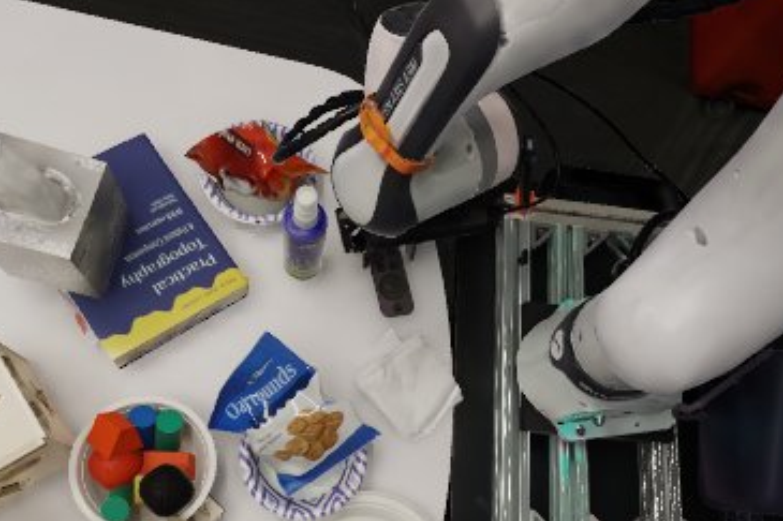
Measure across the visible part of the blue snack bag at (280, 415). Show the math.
Actual span ≈ 16.7 cm
Opposite edges: (231, 375), (338, 462)
Apparent span = √((338 - 231)² + (462 - 375)²) = 138 px
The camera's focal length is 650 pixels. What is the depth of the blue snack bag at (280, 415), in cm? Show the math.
Depth = focal length × actual span / apparent span = 650 × 16.7 / 138 = 78.7 cm
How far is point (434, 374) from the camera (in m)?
0.861
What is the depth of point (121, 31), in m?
0.910
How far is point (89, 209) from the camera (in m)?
0.666
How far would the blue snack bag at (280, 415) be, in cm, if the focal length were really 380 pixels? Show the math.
Depth = focal length × actual span / apparent span = 380 × 16.7 / 138 = 46.0 cm
